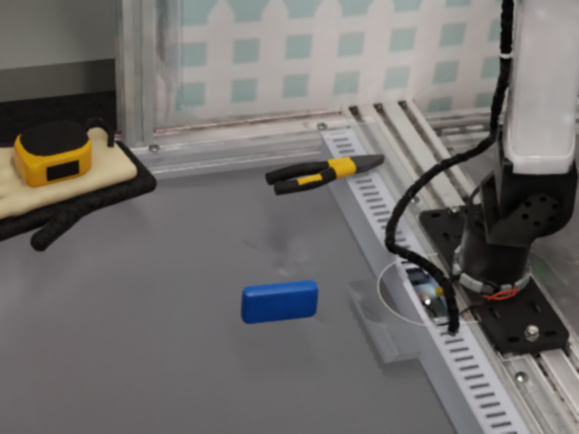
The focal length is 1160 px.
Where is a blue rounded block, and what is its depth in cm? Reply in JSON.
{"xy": [255, 296], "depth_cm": 100.9}
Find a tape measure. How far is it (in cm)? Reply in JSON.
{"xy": [39, 155], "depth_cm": 111.2}
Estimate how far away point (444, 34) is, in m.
1.304
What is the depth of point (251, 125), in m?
1.288
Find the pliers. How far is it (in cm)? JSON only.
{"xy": [348, 165], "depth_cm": 120.5}
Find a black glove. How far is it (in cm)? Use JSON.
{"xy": [54, 213], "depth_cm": 111.5}
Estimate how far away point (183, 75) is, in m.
1.246
